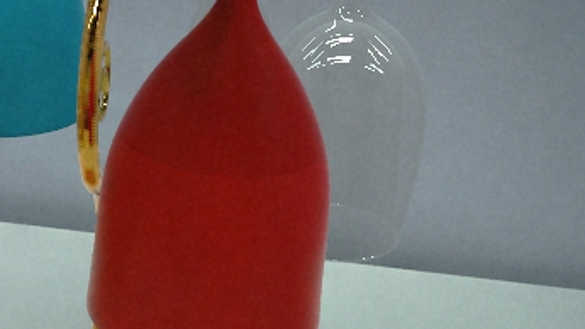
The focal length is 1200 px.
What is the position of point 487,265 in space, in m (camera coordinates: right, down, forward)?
(0.138, 0.071, 0.852)

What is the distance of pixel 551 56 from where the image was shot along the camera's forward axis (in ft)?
2.572

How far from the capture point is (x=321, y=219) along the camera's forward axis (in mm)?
398

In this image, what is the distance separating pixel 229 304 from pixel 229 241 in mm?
22

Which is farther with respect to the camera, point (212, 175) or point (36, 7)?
point (36, 7)

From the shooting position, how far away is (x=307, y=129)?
389mm

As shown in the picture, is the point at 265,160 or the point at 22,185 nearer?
the point at 265,160

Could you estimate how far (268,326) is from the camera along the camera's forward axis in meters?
0.392

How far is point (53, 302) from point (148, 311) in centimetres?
38.9

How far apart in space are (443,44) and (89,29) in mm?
378

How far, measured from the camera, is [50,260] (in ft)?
2.650

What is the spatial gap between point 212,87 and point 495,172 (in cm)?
47.7

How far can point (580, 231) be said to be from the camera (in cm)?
83.6

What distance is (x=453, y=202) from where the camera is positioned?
833 mm

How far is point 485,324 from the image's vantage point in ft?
2.581

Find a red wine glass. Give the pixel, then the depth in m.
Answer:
(238, 217), 0.374 m

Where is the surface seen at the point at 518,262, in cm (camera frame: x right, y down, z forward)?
(15.9, 6.9, 84.9)

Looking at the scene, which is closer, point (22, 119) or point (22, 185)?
point (22, 119)
